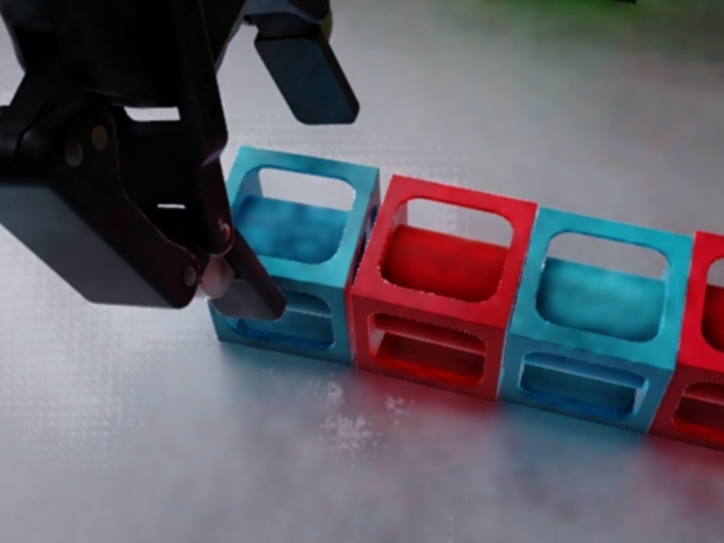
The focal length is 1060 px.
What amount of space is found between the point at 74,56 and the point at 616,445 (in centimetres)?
19.4

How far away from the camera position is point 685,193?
36.7 cm

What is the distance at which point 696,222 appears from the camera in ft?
1.181

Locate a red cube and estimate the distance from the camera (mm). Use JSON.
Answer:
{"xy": [478, 291], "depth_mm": 305}

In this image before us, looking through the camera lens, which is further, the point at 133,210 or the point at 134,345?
the point at 134,345

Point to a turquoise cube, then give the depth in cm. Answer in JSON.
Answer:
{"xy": [569, 326], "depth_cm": 30.0}

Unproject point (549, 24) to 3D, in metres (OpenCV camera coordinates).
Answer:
(0.073, -0.096, 0.414)

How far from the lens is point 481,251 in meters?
0.311

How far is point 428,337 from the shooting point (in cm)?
31.6

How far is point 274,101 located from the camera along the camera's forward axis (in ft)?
1.307

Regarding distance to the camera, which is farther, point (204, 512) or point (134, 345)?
point (134, 345)

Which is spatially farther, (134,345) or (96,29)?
(134,345)

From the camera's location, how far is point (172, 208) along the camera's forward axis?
0.870ft

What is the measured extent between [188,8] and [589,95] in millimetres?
199

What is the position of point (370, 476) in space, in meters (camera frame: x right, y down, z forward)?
(0.003, 0.061, 0.316)

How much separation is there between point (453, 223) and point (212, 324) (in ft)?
0.292

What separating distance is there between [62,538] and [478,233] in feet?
0.541

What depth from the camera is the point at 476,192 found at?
31.5 cm

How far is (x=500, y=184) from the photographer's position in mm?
373
